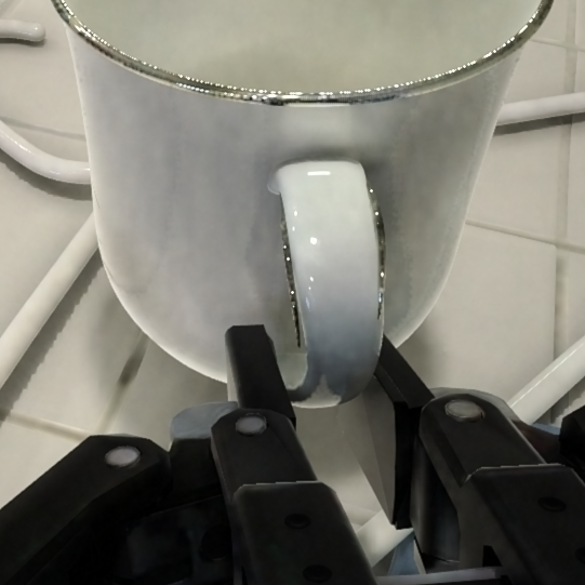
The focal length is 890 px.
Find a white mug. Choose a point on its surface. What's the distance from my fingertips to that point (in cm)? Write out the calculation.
Where the fingertips would meet: at (300, 369), depth ≈ 17.1 cm
White mug: at (262, 31), depth ≈ 21.9 cm
Forward = object depth − fingertip depth = 21.9 − 17.1 = 4.8 cm
Right of the fingertips ≈ -0.3 cm
Down from the fingertips ≈ -7.7 cm
Total distance = √(forward² + right² + down²) = √(4.8² + (-0.3)² + (-7.7)²) = 9.1 cm
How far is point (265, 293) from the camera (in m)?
0.171
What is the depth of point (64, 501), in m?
0.109
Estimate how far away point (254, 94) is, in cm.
13.3
